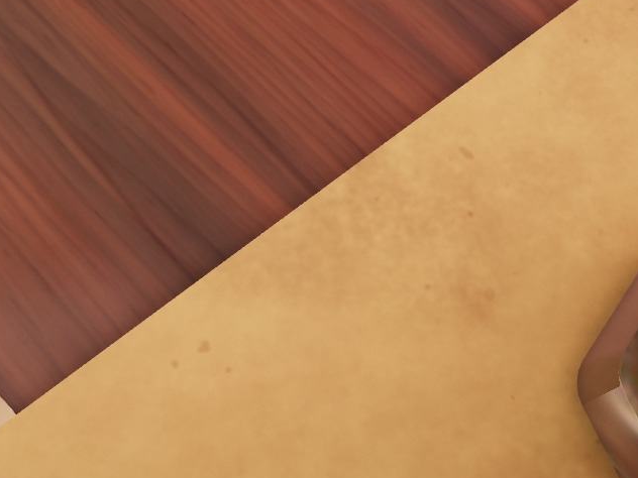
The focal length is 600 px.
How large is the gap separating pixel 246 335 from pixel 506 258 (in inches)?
2.45

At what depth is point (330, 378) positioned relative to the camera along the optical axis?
12.8 centimetres

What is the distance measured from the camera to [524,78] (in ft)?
0.519

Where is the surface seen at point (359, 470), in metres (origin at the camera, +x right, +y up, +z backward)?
(0.008, -0.048, -0.122)

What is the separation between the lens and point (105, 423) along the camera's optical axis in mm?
121

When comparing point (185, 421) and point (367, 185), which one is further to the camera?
point (367, 185)

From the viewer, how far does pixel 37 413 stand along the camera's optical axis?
0.121 m

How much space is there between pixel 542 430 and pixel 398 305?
41mm

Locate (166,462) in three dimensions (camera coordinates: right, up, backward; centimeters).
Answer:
(-3.1, -4.6, -12.0)

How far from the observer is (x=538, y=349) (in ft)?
0.438

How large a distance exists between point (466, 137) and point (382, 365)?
61 mm

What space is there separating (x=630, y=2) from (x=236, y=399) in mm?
148

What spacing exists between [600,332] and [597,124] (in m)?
0.054

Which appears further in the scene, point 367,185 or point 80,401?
point 367,185

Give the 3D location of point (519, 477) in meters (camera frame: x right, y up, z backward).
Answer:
(0.042, -0.050, -0.124)

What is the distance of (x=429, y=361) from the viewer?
0.429ft

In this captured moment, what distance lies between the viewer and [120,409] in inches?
4.82

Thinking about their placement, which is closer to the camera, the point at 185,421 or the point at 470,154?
the point at 185,421

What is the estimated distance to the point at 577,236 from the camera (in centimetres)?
14.4

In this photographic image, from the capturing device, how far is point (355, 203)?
0.468 ft
